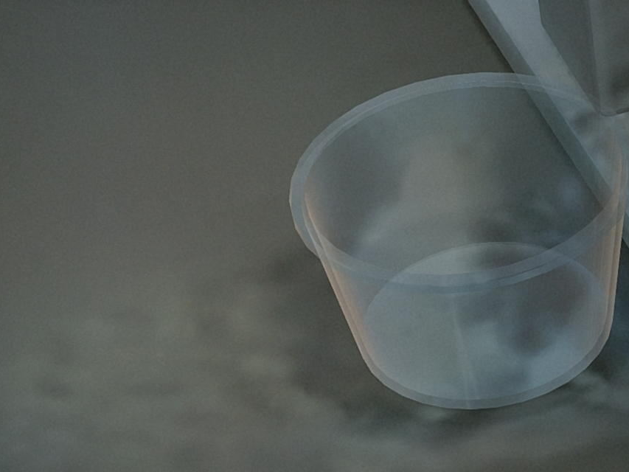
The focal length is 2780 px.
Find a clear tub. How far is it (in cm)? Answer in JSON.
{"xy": [522, 279], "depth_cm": 99.7}
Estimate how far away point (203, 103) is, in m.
1.242
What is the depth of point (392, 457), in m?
1.038
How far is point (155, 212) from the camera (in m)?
1.183
